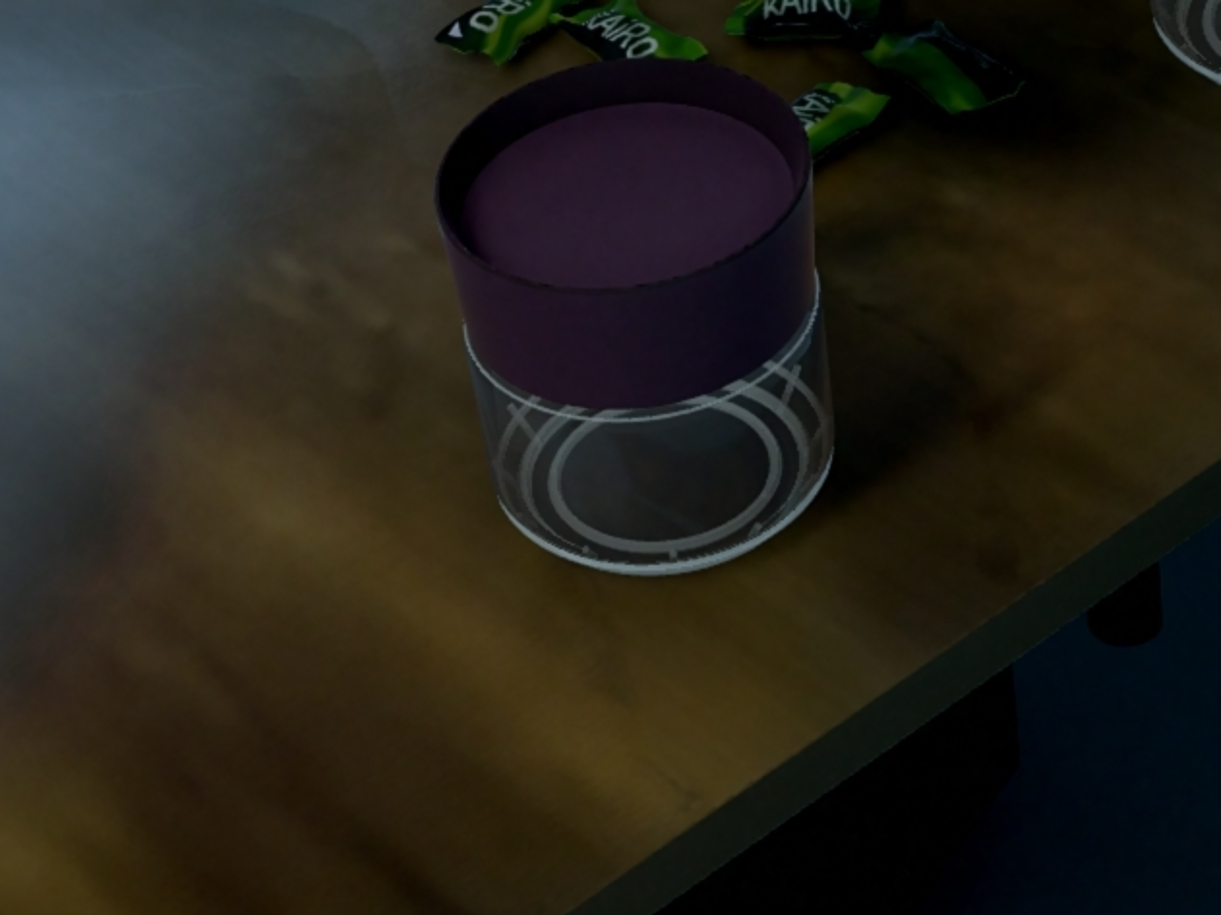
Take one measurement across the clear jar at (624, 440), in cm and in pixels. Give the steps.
True span ≈ 8.8 cm
Edges: (488, 463), (831, 406)
Span in the image = √((831 - 488)² + (463 - 406)²) = 348 px
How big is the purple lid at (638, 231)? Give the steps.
True span ≈ 9.0 cm
Edges: (450, 269), (812, 197)
Span in the image = √((812 - 450)² + (269 - 197)²) = 369 px
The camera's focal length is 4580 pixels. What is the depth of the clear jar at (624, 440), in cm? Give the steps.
Depth = focal length × true span / span in the image = 4580 × 8.8 / 348 = 115.8 cm
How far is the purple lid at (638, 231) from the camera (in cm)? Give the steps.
Depth = focal length × true span / span in the image = 4580 × 9.0 / 369 = 111.7 cm
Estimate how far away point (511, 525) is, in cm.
119.4
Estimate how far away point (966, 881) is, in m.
2.075
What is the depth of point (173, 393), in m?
1.257
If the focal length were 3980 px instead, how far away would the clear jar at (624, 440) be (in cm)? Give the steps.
Depth = focal length × true span / span in the image = 3980 × 8.8 / 348 = 100.6 cm
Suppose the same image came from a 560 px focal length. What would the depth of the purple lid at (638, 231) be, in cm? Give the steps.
Depth = focal length × true span / span in the image = 560 × 9.0 / 369 = 13.7 cm
